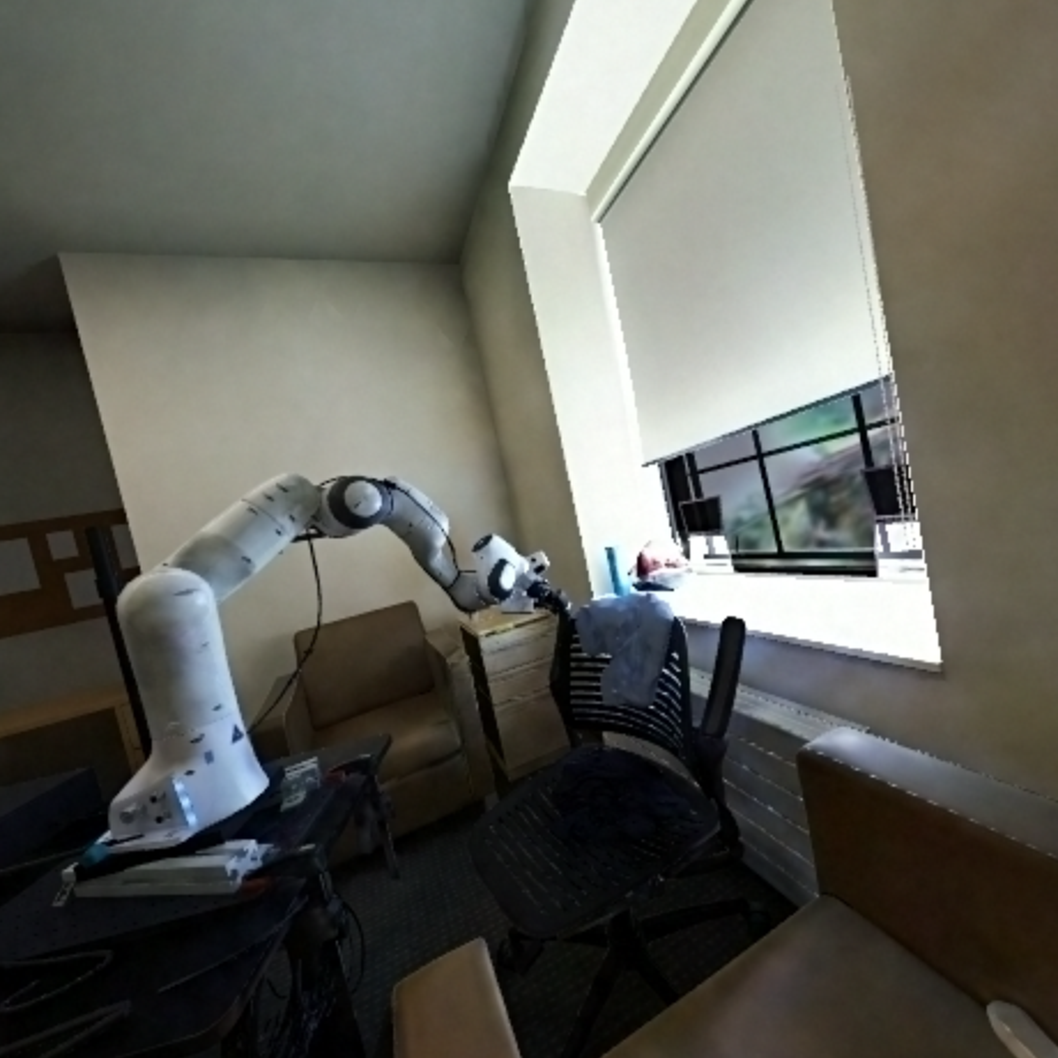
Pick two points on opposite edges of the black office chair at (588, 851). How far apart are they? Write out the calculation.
Real size ≈ 55.1 cm
Endpoints: (471, 862), (738, 839)
Size in pixels = √((738 − 471)² + (862 − 839)²) = 268 px
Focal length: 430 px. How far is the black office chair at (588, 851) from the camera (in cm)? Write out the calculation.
Depth = focal length × real size / size in pixels = 430 × 55.1 / 268 = 88.4 cm
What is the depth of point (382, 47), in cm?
140.7
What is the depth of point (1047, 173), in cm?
52.8
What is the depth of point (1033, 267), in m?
0.554
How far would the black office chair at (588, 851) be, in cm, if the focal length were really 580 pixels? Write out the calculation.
Depth = focal length × real size / size in pixels = 580 × 55.1 / 268 = 119.2 cm
